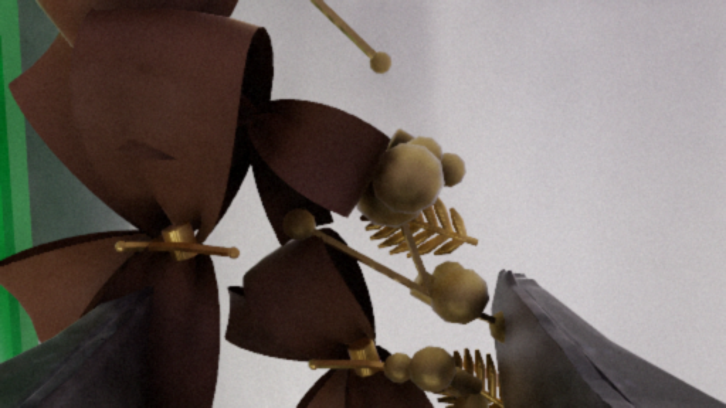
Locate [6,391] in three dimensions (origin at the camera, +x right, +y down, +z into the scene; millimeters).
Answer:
(-41, 22, 90)

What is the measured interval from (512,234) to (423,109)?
50 millimetres

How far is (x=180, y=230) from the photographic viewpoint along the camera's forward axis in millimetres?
133

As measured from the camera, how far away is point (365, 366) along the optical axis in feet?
0.475

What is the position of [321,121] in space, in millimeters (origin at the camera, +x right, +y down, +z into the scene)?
(-7, -13, 122)

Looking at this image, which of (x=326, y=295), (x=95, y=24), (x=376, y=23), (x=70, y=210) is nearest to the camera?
(x=95, y=24)

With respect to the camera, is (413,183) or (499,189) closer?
(413,183)

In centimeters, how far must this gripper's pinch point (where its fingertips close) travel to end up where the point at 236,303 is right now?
2.6

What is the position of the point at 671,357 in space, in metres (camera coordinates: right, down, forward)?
(0.103, 0.051, 0.260)

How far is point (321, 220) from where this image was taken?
140 mm

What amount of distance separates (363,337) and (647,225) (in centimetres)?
13.3

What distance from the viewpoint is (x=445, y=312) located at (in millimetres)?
136

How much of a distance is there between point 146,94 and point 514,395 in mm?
79

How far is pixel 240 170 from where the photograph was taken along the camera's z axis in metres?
0.137

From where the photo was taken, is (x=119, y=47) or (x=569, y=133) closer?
(x=119, y=47)

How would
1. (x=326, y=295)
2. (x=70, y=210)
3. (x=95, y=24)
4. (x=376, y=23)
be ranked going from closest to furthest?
(x=95, y=24) < (x=326, y=295) < (x=376, y=23) < (x=70, y=210)

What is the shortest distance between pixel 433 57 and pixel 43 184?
130 millimetres

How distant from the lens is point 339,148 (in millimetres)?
122

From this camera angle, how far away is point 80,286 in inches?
5.82

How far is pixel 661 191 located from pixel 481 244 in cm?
5.8

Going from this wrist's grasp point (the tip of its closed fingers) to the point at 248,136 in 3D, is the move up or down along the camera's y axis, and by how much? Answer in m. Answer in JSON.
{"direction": "up", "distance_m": 0.022}

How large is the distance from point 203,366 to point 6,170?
0.087 metres

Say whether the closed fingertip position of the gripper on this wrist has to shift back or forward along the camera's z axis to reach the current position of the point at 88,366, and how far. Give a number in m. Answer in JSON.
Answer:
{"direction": "back", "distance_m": 0.042}

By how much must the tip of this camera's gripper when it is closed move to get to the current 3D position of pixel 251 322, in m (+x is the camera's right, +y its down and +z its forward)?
(-0.018, 0.013, 0.013)

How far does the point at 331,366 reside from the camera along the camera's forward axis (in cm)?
14.5

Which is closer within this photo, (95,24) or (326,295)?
(95,24)

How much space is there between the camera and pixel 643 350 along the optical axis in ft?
0.851
